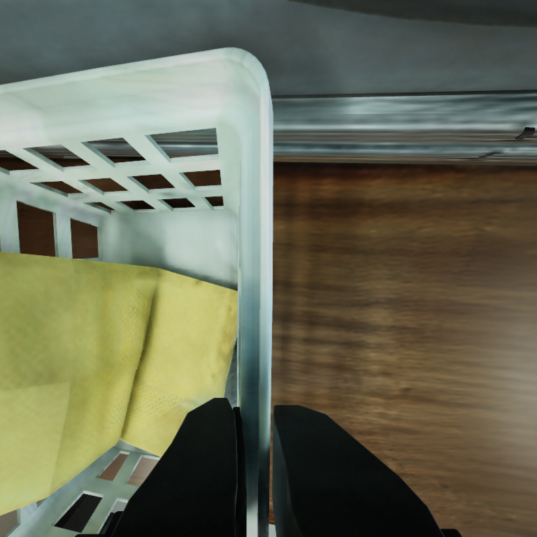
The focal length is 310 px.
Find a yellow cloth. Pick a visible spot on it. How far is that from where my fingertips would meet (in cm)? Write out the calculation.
Where the fingertips would meet: at (255, 433), depth ~ 7.8 cm
Yellow cloth: at (53, 330), depth ~ 8.8 cm
Ahead = object depth - fingertip depth = 8.8 - 7.8 = 1.0 cm
Right of the fingertips ~ -5.6 cm
Down from the fingertips ~ -2.4 cm
Total distance = sqrt(ahead**2 + right**2 + down**2) = sqrt(1.0**2 + (-5.6)**2 + (-2.4)**2) = 6.2 cm
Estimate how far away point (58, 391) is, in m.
0.087
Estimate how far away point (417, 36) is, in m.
0.067
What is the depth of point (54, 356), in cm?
8.7
